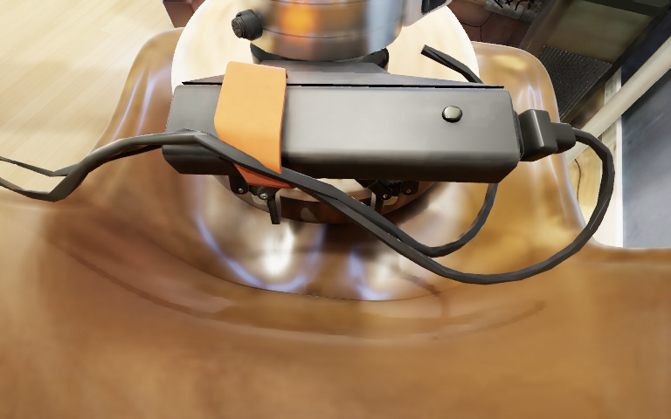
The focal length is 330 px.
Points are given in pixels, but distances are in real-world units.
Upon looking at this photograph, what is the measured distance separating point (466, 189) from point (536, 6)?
0.834 meters

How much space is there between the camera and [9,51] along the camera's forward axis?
1.166 m

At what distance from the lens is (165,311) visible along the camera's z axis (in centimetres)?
17.8

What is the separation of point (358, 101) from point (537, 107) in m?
0.352

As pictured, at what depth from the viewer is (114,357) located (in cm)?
10.6

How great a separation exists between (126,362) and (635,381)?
0.153 m

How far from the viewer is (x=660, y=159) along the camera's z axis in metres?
0.779

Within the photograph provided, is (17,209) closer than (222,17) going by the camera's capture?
Yes

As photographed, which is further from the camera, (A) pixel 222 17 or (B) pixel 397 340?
(A) pixel 222 17

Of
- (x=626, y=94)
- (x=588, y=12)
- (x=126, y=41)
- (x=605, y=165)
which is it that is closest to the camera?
(x=605, y=165)

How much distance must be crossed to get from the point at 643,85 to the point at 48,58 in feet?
5.672

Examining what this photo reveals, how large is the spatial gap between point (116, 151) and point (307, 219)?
227 millimetres

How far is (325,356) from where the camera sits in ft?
0.457

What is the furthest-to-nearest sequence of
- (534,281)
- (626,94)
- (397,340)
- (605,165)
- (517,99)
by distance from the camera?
(626,94) → (517,99) → (534,281) → (397,340) → (605,165)

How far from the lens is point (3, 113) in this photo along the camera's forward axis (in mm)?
1028

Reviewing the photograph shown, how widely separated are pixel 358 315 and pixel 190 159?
0.201m

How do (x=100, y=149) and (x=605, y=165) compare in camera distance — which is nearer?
(x=100, y=149)

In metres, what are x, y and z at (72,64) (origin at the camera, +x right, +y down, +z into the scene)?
(-0.910, -0.502, 1.140)

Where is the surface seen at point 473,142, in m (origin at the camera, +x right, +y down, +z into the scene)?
(0.054, -0.026, 0.128)

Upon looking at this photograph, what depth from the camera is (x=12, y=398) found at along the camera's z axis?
7.5 cm

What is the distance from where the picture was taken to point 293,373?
0.381 ft

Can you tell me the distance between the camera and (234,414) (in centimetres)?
8.4

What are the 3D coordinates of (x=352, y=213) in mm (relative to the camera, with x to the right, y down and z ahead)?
(7, 2, 136)
